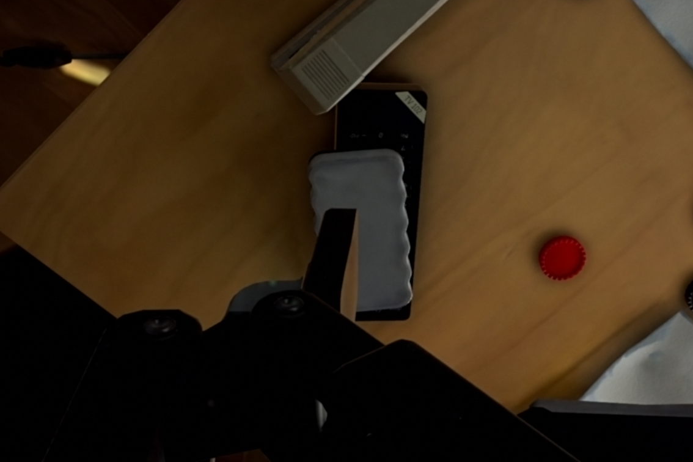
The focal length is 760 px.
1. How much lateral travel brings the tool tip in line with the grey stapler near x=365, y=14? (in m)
0.058 left
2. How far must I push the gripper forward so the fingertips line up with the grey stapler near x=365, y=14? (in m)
0.251
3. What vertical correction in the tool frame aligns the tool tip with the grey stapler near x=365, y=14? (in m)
0.003 up
